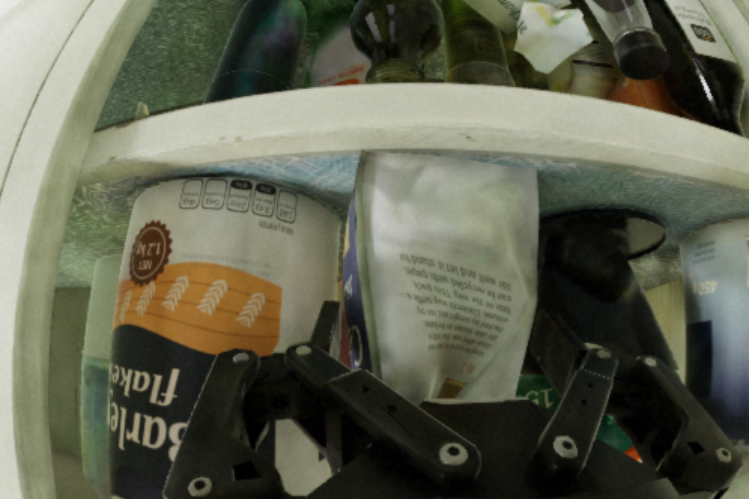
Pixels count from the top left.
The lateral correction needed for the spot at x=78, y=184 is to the left.
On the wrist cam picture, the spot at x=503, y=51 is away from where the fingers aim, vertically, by 0.164 meters up.
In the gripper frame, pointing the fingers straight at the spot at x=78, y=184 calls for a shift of 0.186 meters to the left and 0.070 meters up.
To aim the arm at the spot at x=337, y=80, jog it 0.064 meters to the left and 0.141 meters up.
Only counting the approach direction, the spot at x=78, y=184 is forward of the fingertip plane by 0.012 meters.
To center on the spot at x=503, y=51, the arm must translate right.
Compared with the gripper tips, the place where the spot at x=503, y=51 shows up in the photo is higher.
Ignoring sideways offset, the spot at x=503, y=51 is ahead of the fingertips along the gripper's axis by 0.177 meters.
